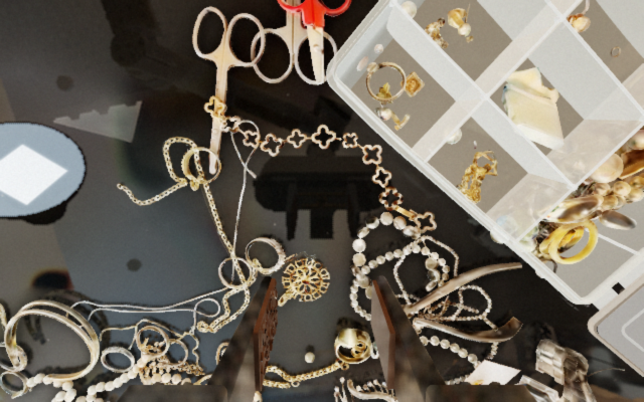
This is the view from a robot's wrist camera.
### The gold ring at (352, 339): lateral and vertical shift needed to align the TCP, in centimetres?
Right 2 centimetres, down 5 centimetres.

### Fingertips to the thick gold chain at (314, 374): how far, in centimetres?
11 centimetres.

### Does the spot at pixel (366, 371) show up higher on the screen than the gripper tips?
No.

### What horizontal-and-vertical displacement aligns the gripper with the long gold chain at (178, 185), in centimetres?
Left 9 centimetres, up 5 centimetres.

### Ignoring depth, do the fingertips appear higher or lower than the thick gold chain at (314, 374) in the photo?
Higher.

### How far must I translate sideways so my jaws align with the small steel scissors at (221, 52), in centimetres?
Left 6 centimetres.

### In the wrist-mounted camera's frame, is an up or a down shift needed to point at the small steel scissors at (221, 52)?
Up.

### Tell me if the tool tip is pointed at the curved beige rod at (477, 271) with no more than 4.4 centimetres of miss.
No.

